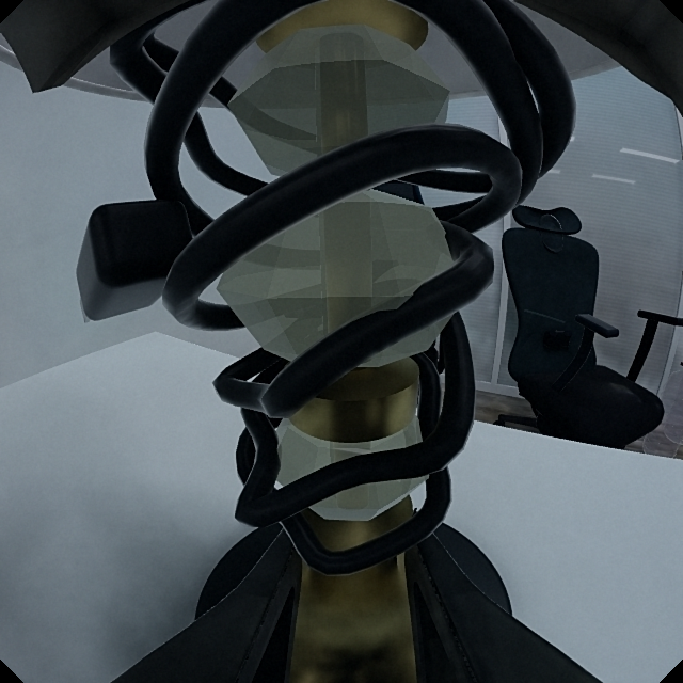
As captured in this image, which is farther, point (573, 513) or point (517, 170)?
point (573, 513)

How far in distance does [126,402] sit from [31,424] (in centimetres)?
13.1

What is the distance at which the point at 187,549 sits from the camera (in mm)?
139

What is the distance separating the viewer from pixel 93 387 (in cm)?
32.7

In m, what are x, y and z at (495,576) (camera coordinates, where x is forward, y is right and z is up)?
(0.101, 0.067, -0.102)

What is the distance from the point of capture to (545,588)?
10.2cm

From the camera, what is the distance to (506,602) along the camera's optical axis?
8.8cm

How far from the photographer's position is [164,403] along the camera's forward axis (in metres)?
0.297

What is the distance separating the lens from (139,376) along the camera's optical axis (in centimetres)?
36.3

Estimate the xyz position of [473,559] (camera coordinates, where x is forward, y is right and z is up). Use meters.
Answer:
(0.113, 0.059, -0.098)

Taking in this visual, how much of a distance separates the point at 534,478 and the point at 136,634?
9.91 inches

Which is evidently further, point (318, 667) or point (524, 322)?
point (524, 322)

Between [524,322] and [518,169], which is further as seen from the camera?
[524,322]

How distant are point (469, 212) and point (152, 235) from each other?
0.209ft

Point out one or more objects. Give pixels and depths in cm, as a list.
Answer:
- office chair (600, 398): 87.6 cm

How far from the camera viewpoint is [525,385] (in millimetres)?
1071

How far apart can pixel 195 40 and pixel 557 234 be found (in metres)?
1.416

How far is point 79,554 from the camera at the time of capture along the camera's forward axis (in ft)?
0.378
